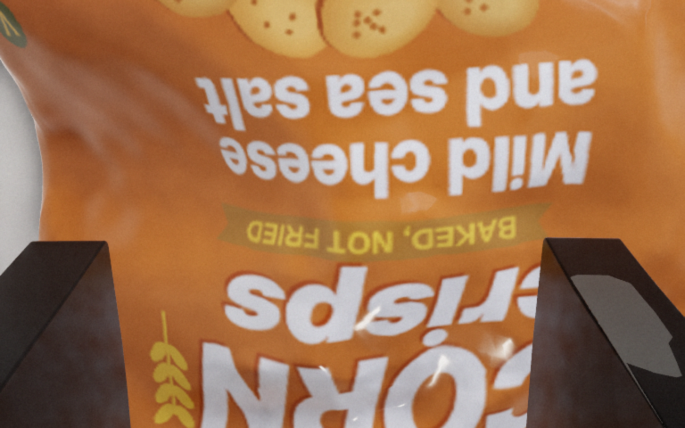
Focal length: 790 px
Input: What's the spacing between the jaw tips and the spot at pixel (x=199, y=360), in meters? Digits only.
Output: 0.060
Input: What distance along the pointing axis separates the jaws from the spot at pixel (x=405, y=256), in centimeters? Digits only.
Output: 3.8
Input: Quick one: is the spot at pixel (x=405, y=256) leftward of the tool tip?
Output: no
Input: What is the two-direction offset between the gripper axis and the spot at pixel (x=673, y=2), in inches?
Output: 1.9 to the right, 1.1 up
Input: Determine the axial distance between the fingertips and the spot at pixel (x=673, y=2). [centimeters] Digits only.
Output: 4.7
